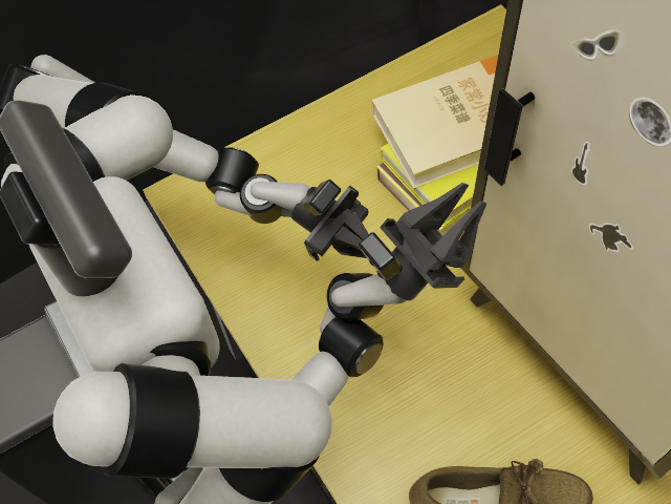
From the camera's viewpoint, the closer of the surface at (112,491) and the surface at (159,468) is the surface at (159,468).
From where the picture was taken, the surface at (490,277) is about 48.5 inches away.
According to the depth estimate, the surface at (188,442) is 28.3 inches from the camera.
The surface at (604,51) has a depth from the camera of 29.7 inches.
